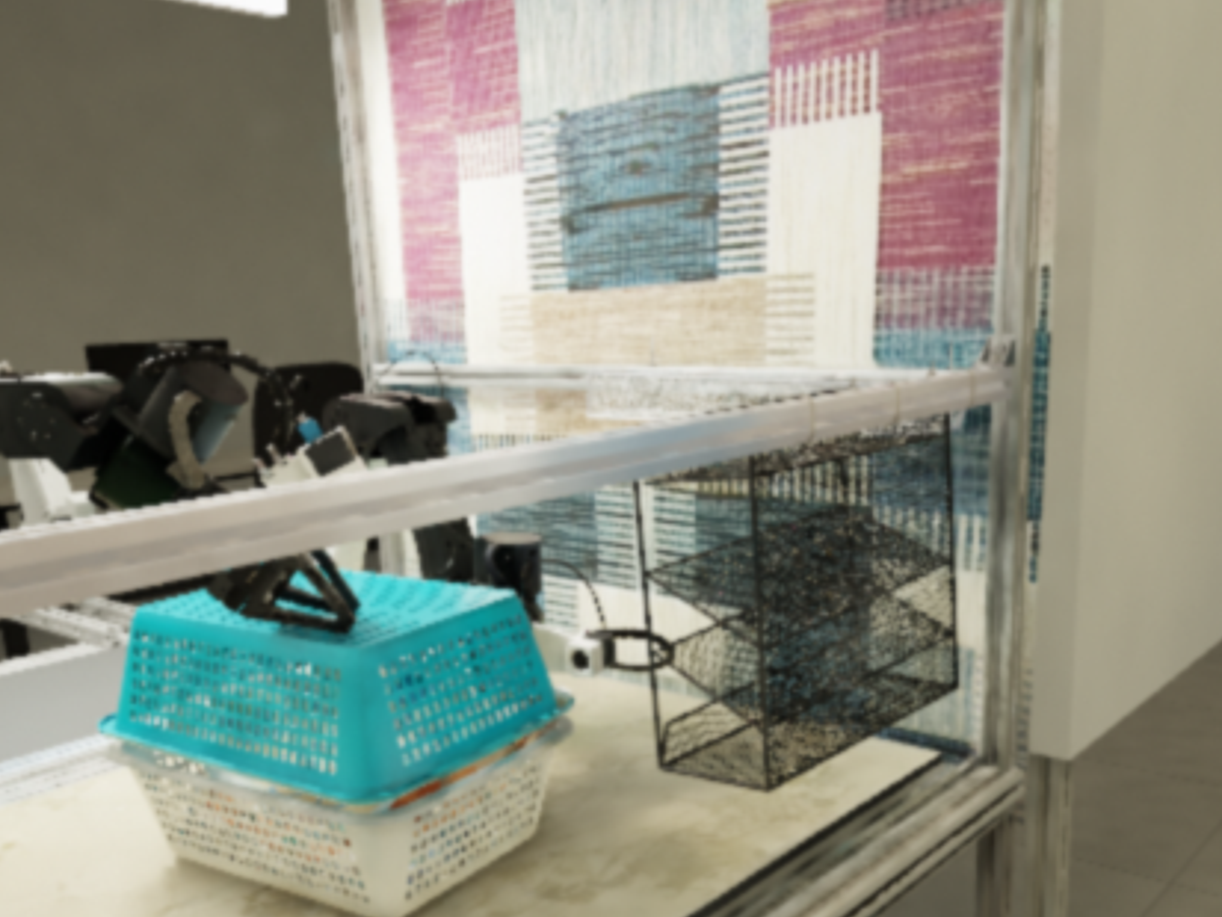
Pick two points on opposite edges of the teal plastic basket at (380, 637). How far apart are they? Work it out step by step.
Physical span ~ 37.3 cm
Opposite edges: (124, 659), (564, 714)
Apparent span = sqrt((564 - 124)**2 + (714 - 659)**2) = 443 px
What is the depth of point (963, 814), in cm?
111.9
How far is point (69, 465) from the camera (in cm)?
83.7
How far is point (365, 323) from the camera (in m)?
1.78
